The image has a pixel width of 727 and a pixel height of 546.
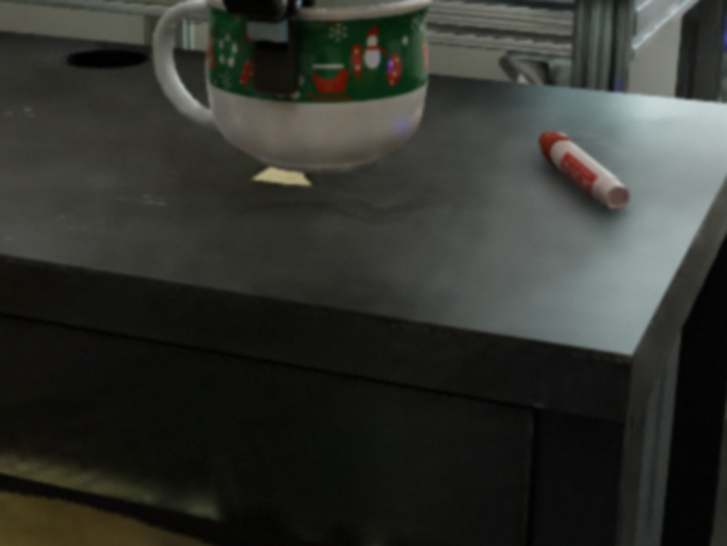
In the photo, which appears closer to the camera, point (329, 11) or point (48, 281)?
point (329, 11)

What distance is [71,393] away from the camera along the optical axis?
0.803 m

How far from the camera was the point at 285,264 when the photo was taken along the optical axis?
2.556 ft

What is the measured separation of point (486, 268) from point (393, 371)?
9.0 cm

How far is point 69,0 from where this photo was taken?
1.312 metres

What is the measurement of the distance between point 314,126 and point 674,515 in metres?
0.627

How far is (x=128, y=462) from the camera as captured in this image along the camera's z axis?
80.4 cm

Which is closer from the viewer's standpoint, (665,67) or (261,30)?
(261,30)

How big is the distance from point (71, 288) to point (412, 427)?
195 mm

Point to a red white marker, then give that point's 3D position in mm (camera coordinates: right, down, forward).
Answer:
(572, 165), at (128, -66, 911)

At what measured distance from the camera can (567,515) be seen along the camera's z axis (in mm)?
718

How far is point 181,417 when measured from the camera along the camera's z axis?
78.2 cm

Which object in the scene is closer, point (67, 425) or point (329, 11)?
point (329, 11)

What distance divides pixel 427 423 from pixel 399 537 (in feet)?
0.224

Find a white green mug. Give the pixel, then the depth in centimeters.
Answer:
(325, 133), 73.4 centimeters

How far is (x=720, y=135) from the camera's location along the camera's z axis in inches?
40.70

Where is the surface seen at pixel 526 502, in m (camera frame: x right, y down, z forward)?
(0.079, 0.111, 0.724)

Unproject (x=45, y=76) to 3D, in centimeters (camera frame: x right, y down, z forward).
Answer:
(-25.1, -15.5, 116.6)

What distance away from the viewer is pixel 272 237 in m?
0.819
